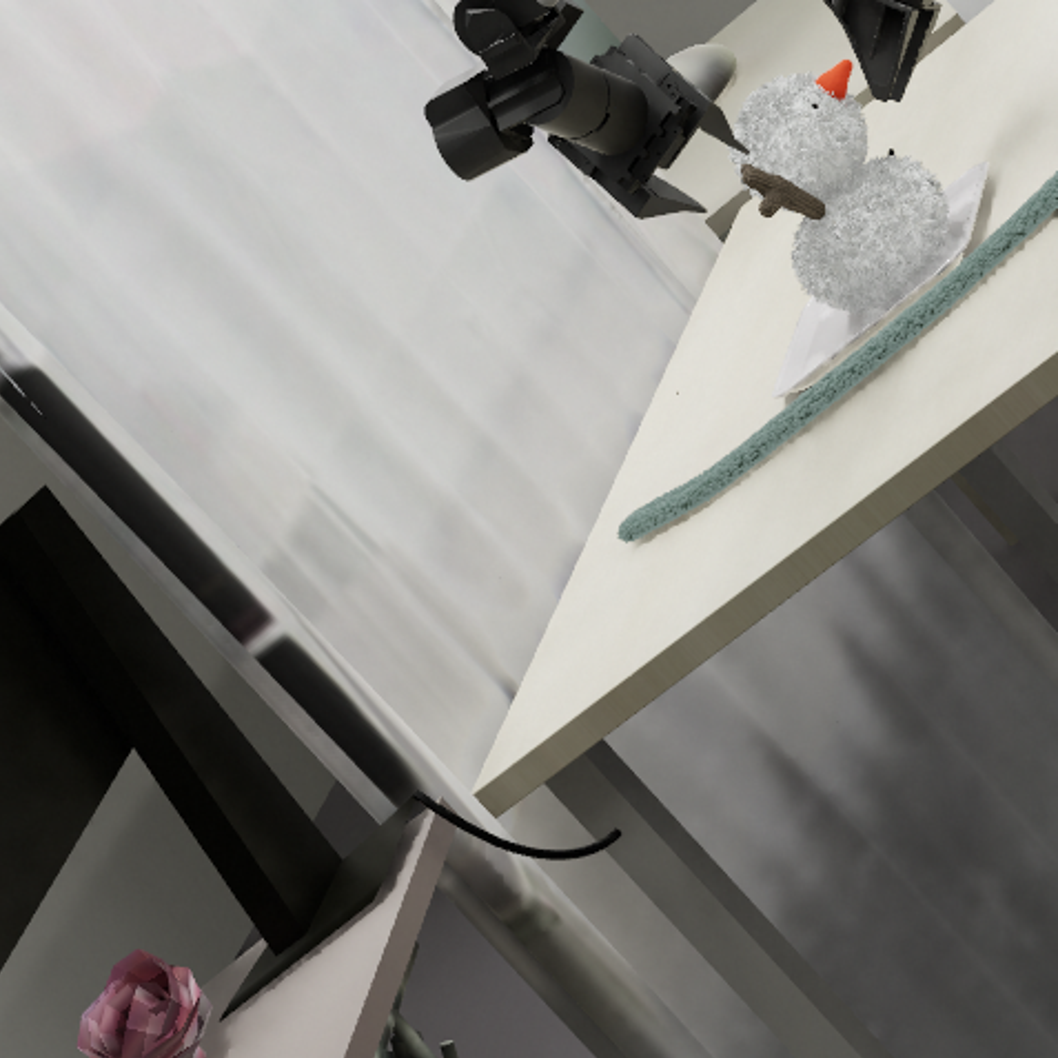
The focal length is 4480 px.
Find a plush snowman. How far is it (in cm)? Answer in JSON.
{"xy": [835, 185], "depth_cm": 347.1}
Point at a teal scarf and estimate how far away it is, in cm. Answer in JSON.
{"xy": [839, 375], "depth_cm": 331.7}
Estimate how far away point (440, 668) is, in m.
3.359
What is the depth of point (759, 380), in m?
3.625
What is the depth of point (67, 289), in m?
3.272
